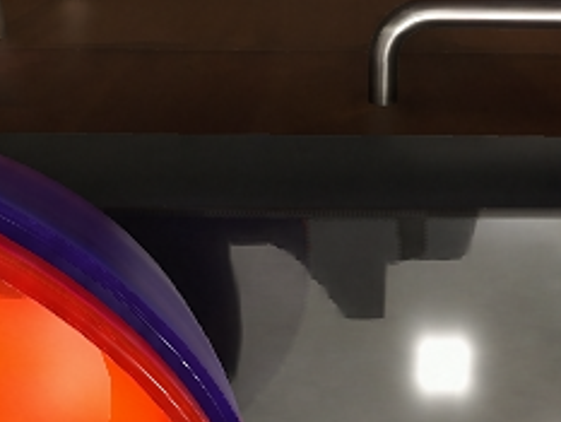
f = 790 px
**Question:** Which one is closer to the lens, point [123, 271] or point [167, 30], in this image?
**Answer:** point [123, 271]

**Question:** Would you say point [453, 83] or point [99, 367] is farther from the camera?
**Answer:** point [453, 83]

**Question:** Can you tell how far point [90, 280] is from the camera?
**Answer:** 104 mm

